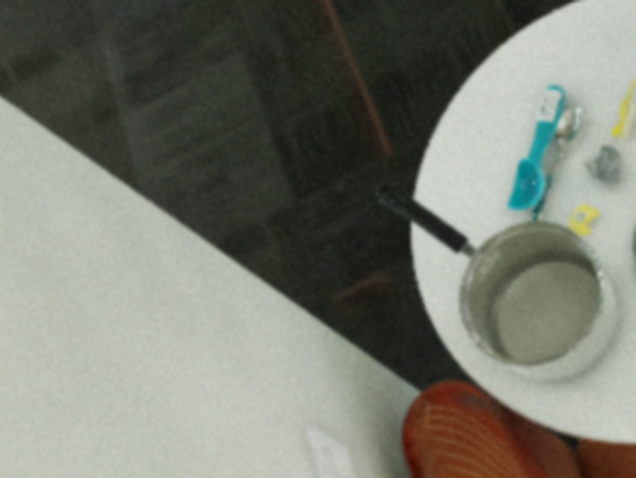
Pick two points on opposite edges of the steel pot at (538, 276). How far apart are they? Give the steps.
Physical span ≈ 14.6 cm
Edge pixels: (459, 292), (561, 225)
Span in the image = sqrt((561 - 459)^2 + (292 - 225)^2) = 122 px
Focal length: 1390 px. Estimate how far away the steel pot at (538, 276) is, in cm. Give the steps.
Distance from the camera = focal length * physical span / span in the image = 1390 * 14.6 / 122 = 166.3 cm
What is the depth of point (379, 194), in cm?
171.7
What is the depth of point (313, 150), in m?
2.786
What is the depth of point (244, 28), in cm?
296.5
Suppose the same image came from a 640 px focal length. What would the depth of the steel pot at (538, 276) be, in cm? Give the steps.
Distance from the camera = focal length * physical span / span in the image = 640 * 14.6 / 122 = 76.6 cm
